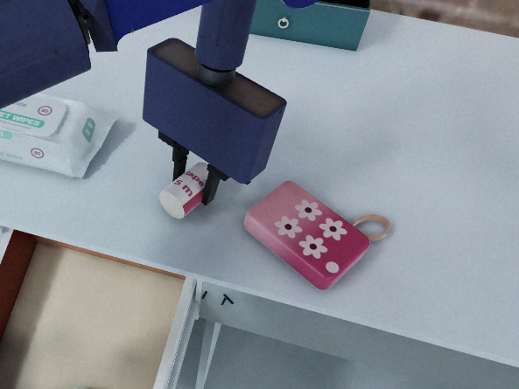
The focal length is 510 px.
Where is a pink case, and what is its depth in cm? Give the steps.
Location: (328, 242)
Edges: (274, 189), (359, 259)
Apparent size = sqrt((359 - 274)^2 + (259 - 189)^2) = 110 px
True size: about 12.9 cm
Distance from the camera = focal length * true size / apparent size = 510 * 12.9 / 110 = 59.8 cm
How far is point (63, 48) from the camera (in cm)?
33.0
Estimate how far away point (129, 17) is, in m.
0.36
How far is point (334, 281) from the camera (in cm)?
56.9
